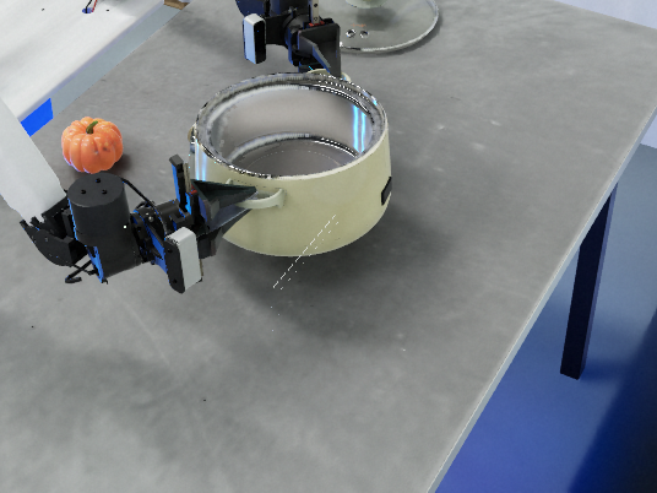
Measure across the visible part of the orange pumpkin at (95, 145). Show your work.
Actual size ≈ 8.1 cm
Edge pixels: (61, 145), (122, 145)
Size in the image = 122 - 61 = 61 px
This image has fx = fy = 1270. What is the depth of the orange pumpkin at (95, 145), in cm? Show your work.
Depth = focal length × actual size / size in the image = 1270 × 8.1 / 61 = 168.6 cm
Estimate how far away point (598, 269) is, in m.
2.301
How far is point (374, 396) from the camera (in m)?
1.453
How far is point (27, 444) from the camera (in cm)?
138.9
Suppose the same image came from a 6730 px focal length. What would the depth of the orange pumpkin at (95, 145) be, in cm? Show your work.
Depth = focal length × actual size / size in the image = 6730 × 8.1 / 61 = 893.7 cm
